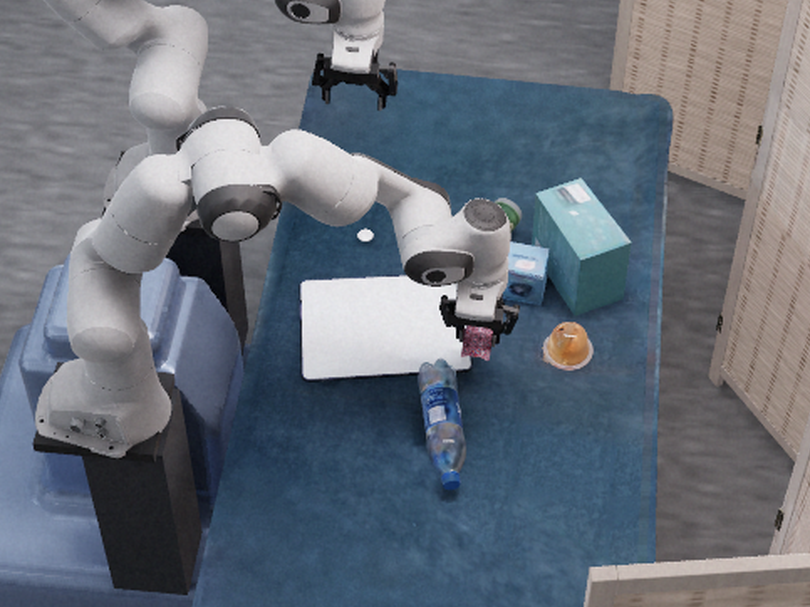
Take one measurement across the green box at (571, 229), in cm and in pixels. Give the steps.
Real size ≈ 24.4 cm
Opposite edges: (546, 189), (616, 301)
Apparent size = sqrt((616 - 546)^2 + (301 - 189)^2) = 132 px
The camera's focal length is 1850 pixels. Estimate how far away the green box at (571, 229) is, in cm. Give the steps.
Distance from the camera = focal length * real size / apparent size = 1850 * 24.4 / 132 = 342.0 cm
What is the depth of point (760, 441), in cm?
412.1
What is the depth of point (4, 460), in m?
3.656
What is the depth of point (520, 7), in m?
4.967
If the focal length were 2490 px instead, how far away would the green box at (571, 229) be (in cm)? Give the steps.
Distance from the camera = focal length * real size / apparent size = 2490 * 24.4 / 132 = 460.3 cm
